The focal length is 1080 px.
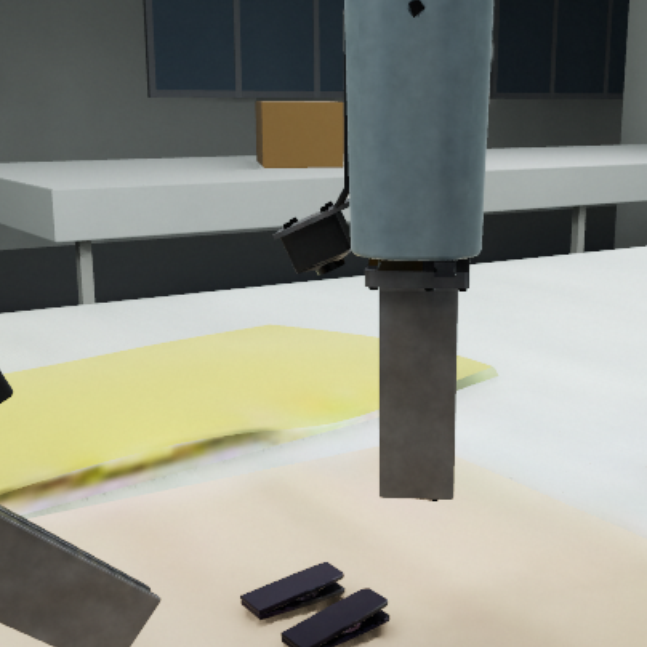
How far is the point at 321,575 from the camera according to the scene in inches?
19.92

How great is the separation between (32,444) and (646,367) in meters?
0.56

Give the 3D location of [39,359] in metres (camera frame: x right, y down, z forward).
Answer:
(-0.265, 0.034, 1.022)

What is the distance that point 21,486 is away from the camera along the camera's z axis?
639 mm

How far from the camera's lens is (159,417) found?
75.4cm

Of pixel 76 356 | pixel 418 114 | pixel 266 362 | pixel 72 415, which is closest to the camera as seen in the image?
pixel 418 114

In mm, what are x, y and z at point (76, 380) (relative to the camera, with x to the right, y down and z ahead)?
(-195, 45, 863)

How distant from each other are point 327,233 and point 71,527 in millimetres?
270

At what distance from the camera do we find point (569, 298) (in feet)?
4.32

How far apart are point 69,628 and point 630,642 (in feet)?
0.80

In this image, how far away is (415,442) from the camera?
0.42 m

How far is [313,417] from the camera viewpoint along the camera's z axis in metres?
0.80

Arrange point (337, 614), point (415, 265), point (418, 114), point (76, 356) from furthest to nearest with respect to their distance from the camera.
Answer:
point (76, 356)
point (337, 614)
point (415, 265)
point (418, 114)

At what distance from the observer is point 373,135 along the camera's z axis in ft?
1.15

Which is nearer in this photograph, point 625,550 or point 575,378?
point 625,550

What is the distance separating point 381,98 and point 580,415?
1.746 ft

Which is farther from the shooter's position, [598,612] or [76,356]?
[76,356]

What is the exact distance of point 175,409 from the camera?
773 mm

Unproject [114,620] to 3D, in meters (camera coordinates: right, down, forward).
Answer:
(-0.071, 0.101, 0.366)

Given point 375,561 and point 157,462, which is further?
point 157,462

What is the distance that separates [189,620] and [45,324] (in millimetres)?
744

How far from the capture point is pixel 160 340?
1.10 m

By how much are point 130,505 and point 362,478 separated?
14.3 cm
